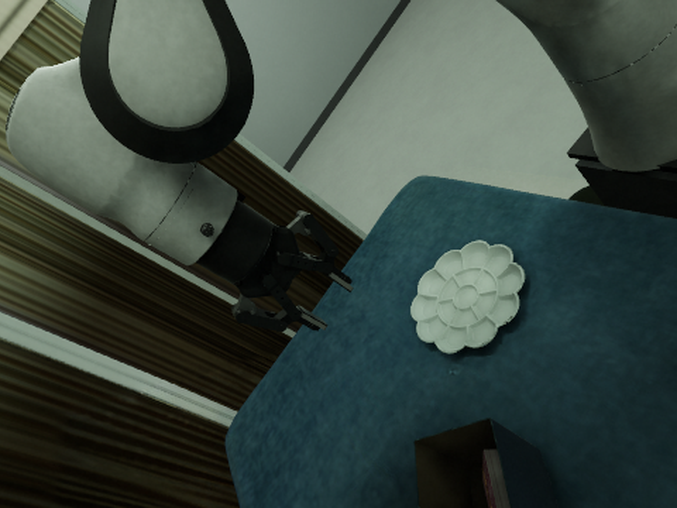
- Depth of pixel (216, 477) from the viewer (inches)? Round it.
- 36 inches
- Depth of the white flower shaped palette at (461, 280) from the viewer (inches)? Round it.
- 25 inches
- Depth of pixel (278, 418) from the viewer (inches)? Round it.
- 30 inches
- Depth of pixel (443, 342) from the viewer (inches)? Round it.
- 23 inches
- Depth of pixel (0, 311) from the viewer (inches)? Round it.
- 30 inches
- Depth of pixel (433, 328) from the viewer (inches)? Round it.
- 24 inches
